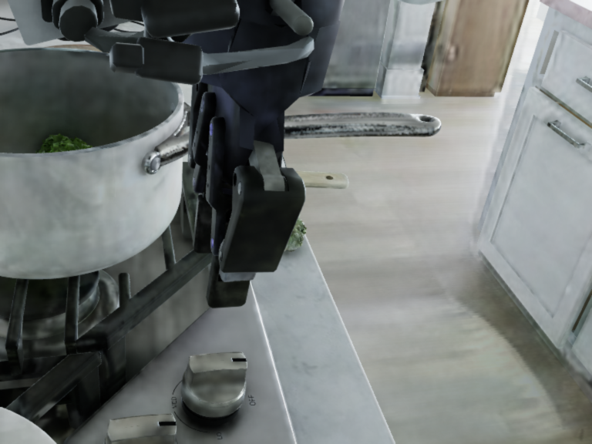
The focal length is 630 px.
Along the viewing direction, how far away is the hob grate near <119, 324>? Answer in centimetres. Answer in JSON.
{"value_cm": 42}

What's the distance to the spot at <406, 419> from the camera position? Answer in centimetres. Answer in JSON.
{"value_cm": 163}

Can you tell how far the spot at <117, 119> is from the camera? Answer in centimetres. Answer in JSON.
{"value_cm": 56}

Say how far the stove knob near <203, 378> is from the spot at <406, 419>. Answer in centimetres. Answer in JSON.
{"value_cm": 134}

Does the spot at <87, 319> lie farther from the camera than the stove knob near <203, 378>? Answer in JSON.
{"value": true}

